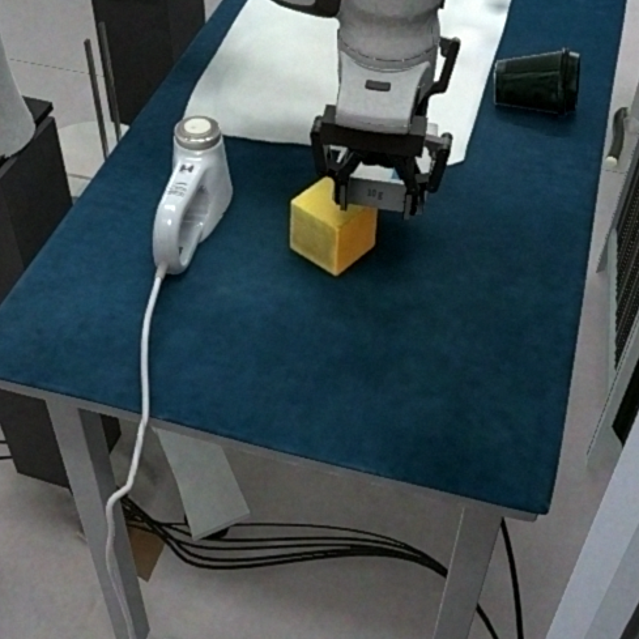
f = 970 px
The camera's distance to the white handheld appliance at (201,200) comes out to 112.0 centimetres.
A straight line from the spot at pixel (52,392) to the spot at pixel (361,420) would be 31.5 centimetres long.
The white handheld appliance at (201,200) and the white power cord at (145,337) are 21.1 centimetres apart.
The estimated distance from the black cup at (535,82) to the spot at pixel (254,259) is 45.8 centimetres.
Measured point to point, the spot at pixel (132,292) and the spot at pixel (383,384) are 30.0 centimetres apart.
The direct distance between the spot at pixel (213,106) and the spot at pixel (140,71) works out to 41.0 centimetres.
